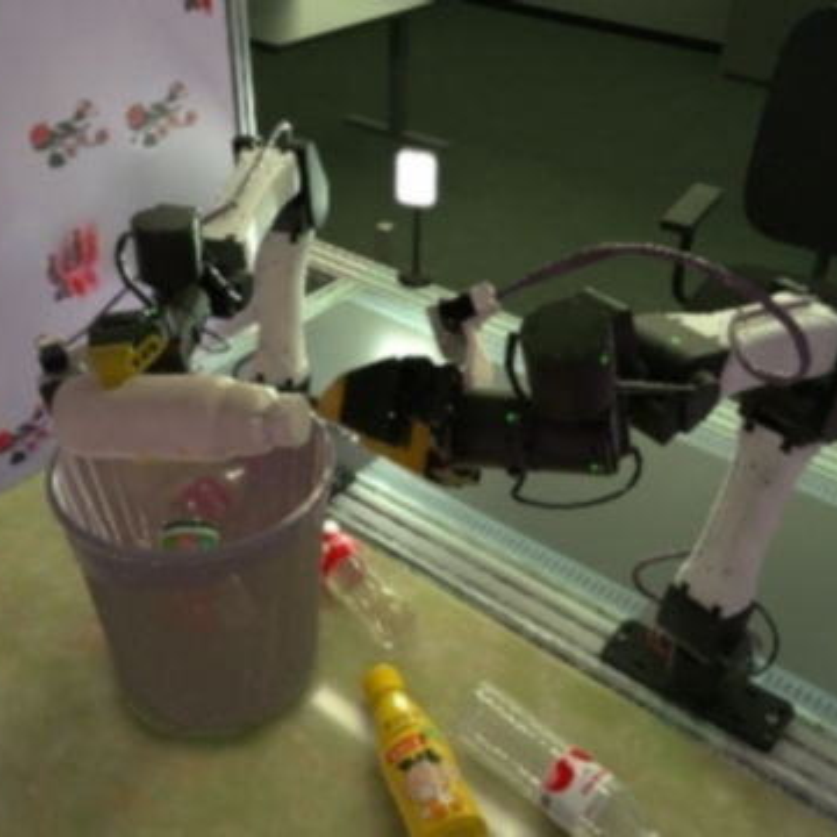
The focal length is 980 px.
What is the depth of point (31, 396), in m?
1.373
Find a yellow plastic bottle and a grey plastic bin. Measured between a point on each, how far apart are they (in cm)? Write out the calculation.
Yellow plastic bottle: at (440, 800), depth ≈ 86.8 cm
Grey plastic bin: at (184, 682), depth ≈ 93.1 cm
Offset across the image ≈ 25.7 cm
Depth offset = 93.1 - 86.8 = 6.3 cm
Distance = √(offset across the image² + depth offset²) = √(25.7² + 6.3²) = 26.5 cm
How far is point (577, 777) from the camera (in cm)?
89.6
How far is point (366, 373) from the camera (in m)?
0.658
